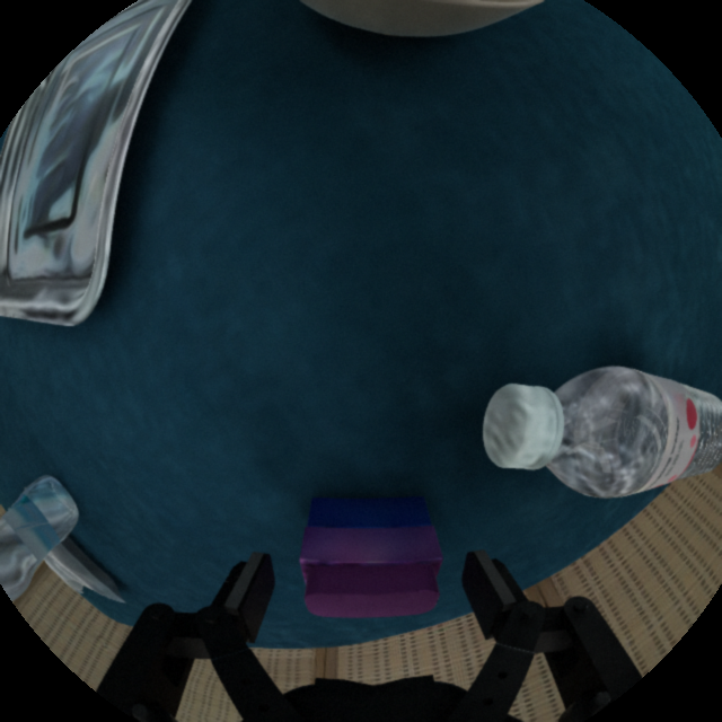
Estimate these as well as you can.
From the purple toy block @ (335,572), how far is the clear bottle @ (605,447)? Roughly is fine.
Around 12 centimeters.
Which is farther from the spot the photo was taken from, the clear bottle @ (605,447) or the point at (49,272)?
The point at (49,272).
What's the range from the camera to the purple toy block @ (335,572)? Roughly is fine.
Around 10 centimeters.
I want to know how far the point at (384,578) is from the camera. Roughly is fine.
Around 10 centimeters.
